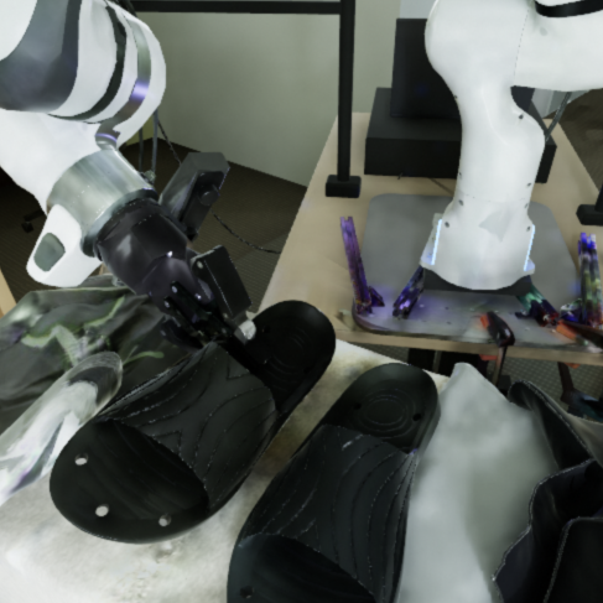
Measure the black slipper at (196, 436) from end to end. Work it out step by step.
Physical size ≈ 28.0 cm
Edges: (69, 521), (335, 344)
Apparent size = √((335 - 69)² + (521 - 344)²) = 320 px
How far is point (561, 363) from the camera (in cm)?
86.1
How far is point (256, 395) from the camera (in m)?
0.401
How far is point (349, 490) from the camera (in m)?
0.334
